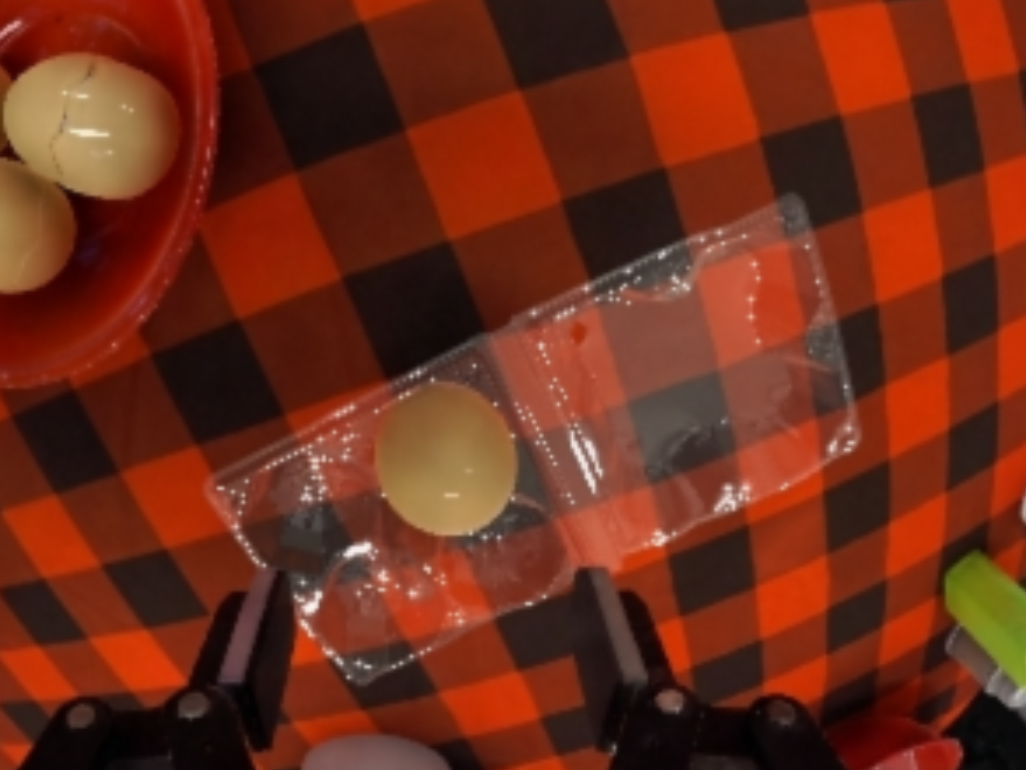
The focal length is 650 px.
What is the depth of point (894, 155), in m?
0.210
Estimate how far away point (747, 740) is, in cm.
8.2
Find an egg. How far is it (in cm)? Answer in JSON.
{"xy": [453, 449], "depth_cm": 17.6}
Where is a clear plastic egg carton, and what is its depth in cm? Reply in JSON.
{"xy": [677, 404], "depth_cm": 23.6}
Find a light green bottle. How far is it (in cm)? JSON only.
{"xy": [1020, 628], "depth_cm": 20.8}
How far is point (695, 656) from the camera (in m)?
0.280
